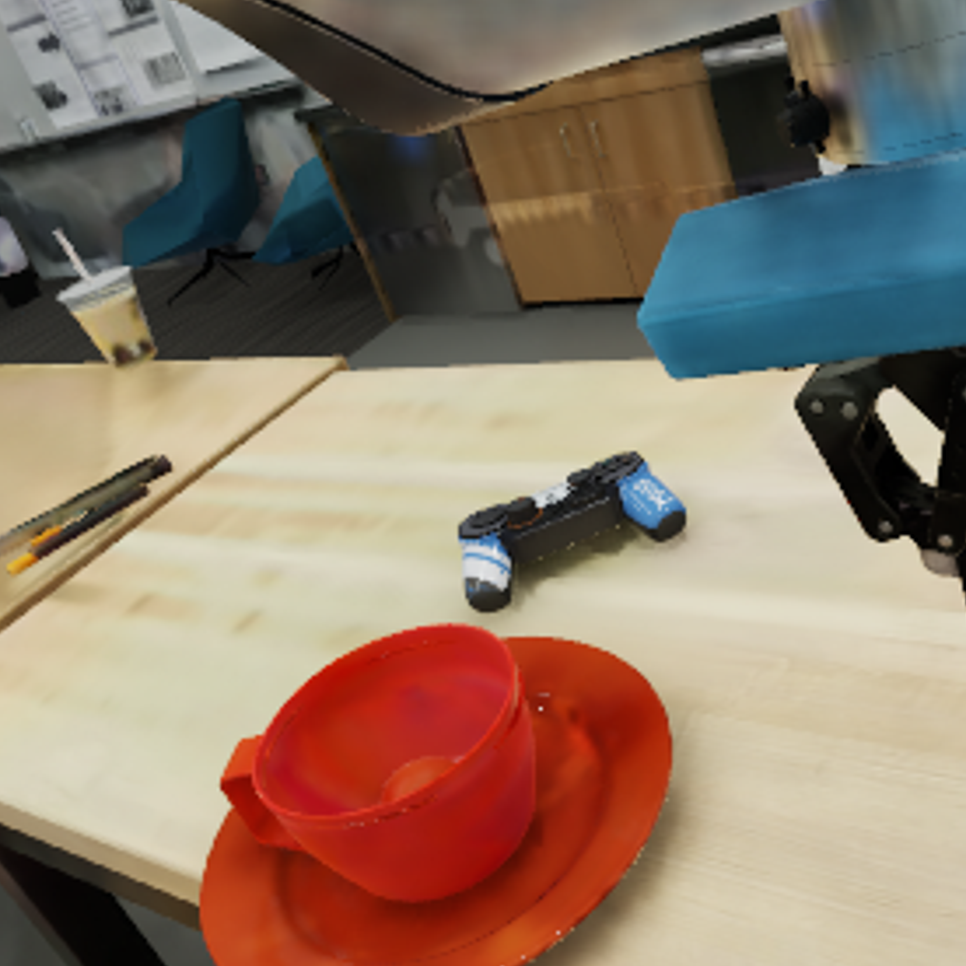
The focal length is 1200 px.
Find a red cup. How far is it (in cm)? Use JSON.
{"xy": [435, 673], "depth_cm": 65.6}
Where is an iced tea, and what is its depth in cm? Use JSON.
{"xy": [120, 302], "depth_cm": 155.7}
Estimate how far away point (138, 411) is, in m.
1.44
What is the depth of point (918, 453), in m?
0.79
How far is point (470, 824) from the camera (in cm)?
55.3
